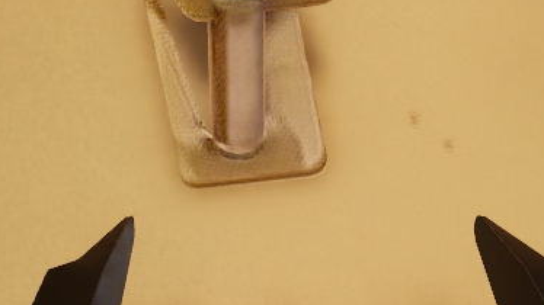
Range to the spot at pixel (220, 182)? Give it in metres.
Approximately 0.306 meters
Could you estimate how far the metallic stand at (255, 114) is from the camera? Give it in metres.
Approximately 0.290 meters
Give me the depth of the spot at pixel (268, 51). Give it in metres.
Approximately 0.328 meters
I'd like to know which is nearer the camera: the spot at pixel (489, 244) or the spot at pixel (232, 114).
The spot at pixel (489, 244)
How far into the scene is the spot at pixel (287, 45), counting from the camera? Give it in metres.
Approximately 0.330 meters
